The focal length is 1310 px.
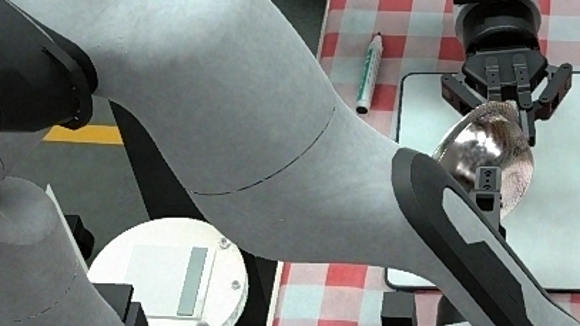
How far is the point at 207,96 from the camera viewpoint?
28.58 inches

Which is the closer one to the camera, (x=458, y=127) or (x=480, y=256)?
(x=480, y=256)

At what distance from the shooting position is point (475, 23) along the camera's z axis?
4.255 ft

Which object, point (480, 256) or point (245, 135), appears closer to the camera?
point (245, 135)

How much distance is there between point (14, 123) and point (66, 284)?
1.545 feet

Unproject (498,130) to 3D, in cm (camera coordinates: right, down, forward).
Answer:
(18.5, -2.9, 116.1)

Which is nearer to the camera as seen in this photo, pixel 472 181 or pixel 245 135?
pixel 245 135

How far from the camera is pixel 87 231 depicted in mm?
2297

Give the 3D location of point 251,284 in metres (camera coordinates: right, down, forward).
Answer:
(-0.058, 0.181, 1.951)

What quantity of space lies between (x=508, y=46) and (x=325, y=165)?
57.0 cm

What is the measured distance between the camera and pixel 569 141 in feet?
4.631

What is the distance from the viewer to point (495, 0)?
4.194ft

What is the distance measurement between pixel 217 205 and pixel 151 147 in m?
0.972

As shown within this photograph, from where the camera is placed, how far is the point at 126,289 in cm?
135.8

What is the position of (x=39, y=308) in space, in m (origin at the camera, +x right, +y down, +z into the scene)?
(-0.227, 0.131, 1.179)

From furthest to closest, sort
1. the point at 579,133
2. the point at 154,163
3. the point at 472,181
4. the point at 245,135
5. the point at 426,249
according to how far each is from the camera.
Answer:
the point at 154,163 → the point at 579,133 → the point at 472,181 → the point at 426,249 → the point at 245,135

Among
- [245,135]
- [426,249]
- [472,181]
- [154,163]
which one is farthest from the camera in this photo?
[154,163]

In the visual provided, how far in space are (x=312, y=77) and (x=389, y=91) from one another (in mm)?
747

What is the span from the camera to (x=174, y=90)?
0.727m

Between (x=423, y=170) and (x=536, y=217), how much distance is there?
58.5 centimetres

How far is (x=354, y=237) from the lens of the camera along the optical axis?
0.782 metres

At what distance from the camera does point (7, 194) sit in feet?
3.762

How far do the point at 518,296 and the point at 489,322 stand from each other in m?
0.026
